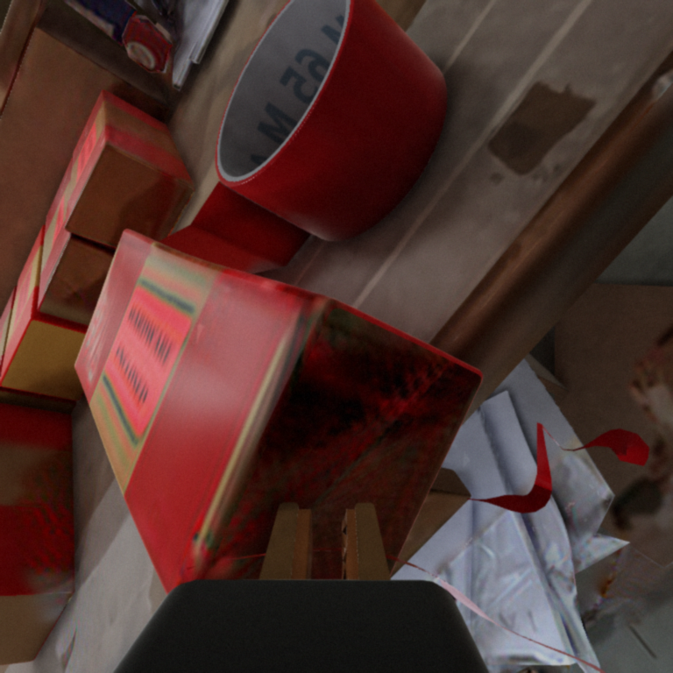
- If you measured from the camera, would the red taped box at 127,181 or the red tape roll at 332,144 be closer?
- The nearer one is the red tape roll.
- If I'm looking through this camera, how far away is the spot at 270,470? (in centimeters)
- Roughly 10.6cm from the viewpoint.
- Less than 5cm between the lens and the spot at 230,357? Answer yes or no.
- no
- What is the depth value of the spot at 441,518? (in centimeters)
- Estimated at 25.7cm.
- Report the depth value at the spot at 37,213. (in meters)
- I'd estimate 0.534m.
